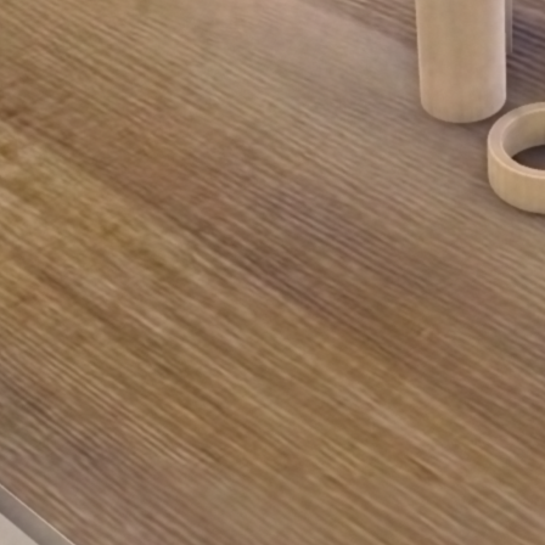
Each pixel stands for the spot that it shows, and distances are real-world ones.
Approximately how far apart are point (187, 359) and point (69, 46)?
184 mm

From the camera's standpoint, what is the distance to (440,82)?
56.6cm

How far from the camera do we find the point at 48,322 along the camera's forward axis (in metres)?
0.520

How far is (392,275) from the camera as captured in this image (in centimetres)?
51.9

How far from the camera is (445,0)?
1.780 feet

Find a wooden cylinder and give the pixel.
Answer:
(459,89)

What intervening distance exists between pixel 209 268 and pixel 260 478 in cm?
9.2

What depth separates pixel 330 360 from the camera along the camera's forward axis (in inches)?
19.45

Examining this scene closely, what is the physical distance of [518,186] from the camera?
1.739 feet

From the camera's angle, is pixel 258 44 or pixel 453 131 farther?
pixel 258 44

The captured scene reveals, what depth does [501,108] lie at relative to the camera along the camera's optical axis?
1.899ft

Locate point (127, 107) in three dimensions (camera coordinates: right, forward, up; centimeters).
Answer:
(-5.2, 60.3, 5.9)

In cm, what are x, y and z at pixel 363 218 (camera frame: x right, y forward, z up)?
(2.9, 54.2, 1.8)

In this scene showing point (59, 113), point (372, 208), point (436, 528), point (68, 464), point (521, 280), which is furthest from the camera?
point (59, 113)

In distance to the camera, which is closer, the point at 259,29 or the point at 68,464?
the point at 68,464

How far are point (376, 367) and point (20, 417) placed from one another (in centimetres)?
10.5

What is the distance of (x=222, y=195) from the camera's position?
0.559m

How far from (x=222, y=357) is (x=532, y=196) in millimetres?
114
